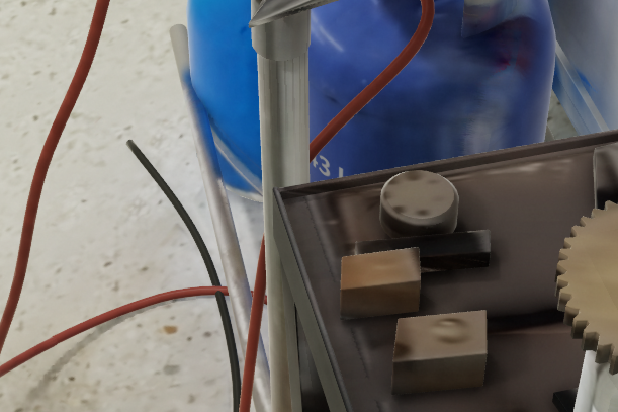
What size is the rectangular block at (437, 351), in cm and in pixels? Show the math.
True size ≈ 6.5 cm
Edges: (393, 356), (486, 347)
Size in pixels = √((486 - 393)² + (356 - 347)²) = 93 px
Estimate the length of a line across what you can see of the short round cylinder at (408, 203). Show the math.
True size ≈ 5.9 cm
Edges: (380, 203), (458, 203)
Size in pixels = 458 - 380 = 78 px
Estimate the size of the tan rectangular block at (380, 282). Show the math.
True size ≈ 5.8 cm
Edges: (341, 288), (420, 278)
Size in pixels = √((420 - 341)² + (288 - 278)²) = 80 px
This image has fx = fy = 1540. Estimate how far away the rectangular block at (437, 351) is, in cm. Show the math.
Distance = focal length × true size / size in pixels = 1540 × 6.5 / 93 = 107.6 cm
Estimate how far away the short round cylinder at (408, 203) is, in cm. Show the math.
Distance = focal length × true size / size in pixels = 1540 × 5.9 / 78 = 116.5 cm
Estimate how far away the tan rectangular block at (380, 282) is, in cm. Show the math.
Distance = focal length × true size / size in pixels = 1540 × 5.8 / 80 = 111.7 cm
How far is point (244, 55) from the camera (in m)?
2.144
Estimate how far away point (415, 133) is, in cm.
164.5
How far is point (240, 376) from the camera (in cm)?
209.2
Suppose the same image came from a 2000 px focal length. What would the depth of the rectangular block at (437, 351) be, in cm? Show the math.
Distance = focal length × true size / size in pixels = 2000 × 6.5 / 93 = 139.8 cm
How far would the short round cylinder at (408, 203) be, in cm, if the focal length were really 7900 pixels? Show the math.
Distance = focal length × true size / size in pixels = 7900 × 5.9 / 78 = 597.6 cm
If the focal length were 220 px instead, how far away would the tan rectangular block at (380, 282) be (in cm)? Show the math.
Distance = focal length × true size / size in pixels = 220 × 5.8 / 80 = 15.9 cm
